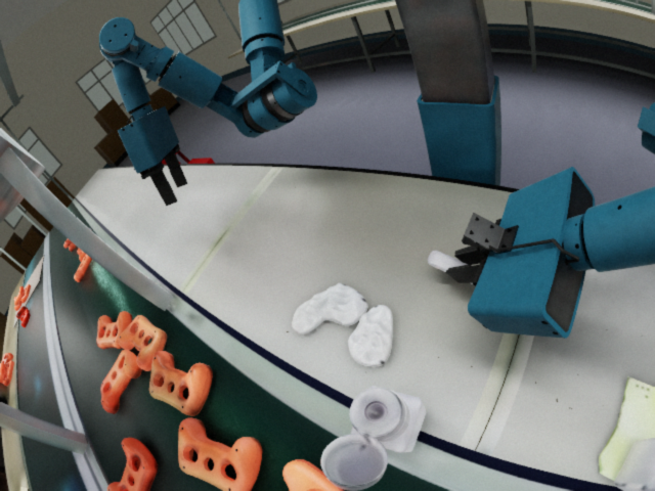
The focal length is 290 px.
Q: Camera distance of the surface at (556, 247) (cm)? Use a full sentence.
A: The surface at (556, 247) lies at roughly 16.6 centimetres from the camera.
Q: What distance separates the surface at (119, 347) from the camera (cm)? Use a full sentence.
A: The photo places the surface at (119, 347) at a depth of 52.3 centimetres.
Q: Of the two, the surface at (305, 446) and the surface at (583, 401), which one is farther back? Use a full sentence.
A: From the camera's viewpoint, the farther of the surface at (305, 446) and the surface at (583, 401) is the surface at (305, 446).
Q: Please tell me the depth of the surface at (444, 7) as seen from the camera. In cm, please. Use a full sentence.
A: In camera coordinates, the surface at (444, 7) has a depth of 30.0 centimetres.
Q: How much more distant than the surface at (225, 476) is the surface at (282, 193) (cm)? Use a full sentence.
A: The extra depth of the surface at (282, 193) over the surface at (225, 476) is 34.1 centimetres.
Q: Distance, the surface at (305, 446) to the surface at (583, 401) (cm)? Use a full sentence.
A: The surface at (583, 401) lies at a distance from the surface at (305, 446) of about 33.3 centimetres.
